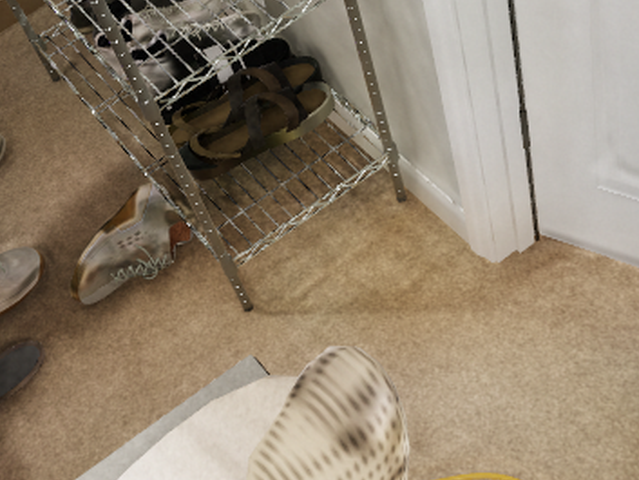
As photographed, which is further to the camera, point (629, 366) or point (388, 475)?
point (629, 366)

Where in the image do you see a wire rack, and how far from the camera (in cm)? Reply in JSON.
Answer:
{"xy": [223, 256], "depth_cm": 199.4}

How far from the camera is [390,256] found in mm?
2143

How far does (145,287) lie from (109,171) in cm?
34.2

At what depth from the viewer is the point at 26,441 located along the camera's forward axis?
2076mm

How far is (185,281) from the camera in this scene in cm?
221.5

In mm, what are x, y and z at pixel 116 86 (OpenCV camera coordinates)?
(-472, -358, 2597)

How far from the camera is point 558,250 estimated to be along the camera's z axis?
206.9 cm

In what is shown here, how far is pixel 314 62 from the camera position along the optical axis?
2.234 metres

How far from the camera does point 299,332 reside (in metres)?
2.086

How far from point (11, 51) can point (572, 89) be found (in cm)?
157.0

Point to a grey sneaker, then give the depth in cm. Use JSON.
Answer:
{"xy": [129, 250], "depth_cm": 217.8}

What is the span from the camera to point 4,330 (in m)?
2.241

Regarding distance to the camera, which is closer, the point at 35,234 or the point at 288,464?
the point at 288,464

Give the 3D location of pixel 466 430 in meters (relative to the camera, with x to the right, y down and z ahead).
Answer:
(0.246, 0.319, 1.899)

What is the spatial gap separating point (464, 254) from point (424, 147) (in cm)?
22.1

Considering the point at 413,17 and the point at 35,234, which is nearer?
the point at 413,17

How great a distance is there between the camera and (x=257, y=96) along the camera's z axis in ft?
7.042

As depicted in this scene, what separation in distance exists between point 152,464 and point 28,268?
1.309 metres

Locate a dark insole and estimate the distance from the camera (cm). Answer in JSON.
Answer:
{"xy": [9, 381], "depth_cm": 215.6}

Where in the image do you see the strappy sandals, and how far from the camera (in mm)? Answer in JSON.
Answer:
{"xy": [234, 144], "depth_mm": 2159}
